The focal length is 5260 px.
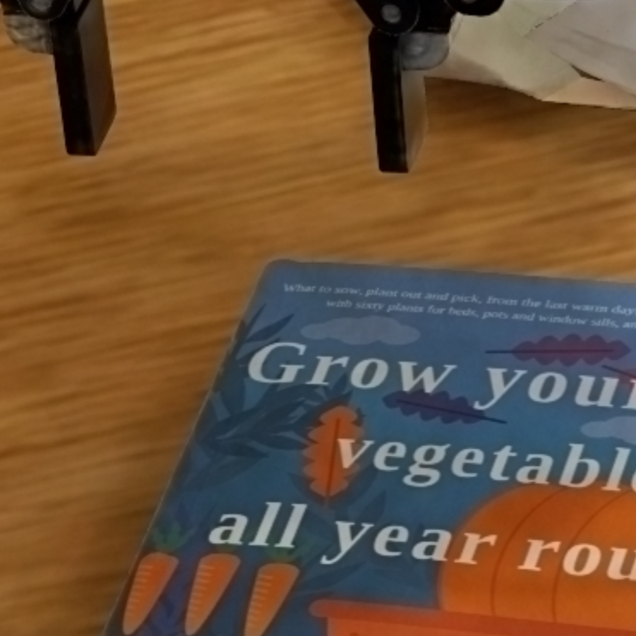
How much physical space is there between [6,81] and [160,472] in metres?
0.165

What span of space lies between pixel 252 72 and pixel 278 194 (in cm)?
5.2

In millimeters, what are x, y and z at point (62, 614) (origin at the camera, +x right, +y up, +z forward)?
(-58, -68, 1201)

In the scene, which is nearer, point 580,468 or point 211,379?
point 580,468

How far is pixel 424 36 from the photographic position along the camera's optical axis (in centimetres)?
120.6

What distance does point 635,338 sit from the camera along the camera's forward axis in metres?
1.201

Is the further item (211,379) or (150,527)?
(211,379)

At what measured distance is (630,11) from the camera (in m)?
1.278

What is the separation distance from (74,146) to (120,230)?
70mm

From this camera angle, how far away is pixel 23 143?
134.0 cm

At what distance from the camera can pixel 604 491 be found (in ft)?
3.811

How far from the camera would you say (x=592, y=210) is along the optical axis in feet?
4.249

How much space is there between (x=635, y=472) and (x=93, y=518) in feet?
0.450

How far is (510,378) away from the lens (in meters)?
1.196

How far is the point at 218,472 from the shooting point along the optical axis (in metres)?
1.186

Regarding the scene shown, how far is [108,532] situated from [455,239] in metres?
0.129

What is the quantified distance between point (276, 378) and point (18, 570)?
75mm

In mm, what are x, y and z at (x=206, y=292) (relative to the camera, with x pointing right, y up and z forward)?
(-27, 6, 1286)

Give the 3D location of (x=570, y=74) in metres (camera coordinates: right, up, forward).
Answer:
(0.062, 0.060, 1.298)

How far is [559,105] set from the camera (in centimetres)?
132.9
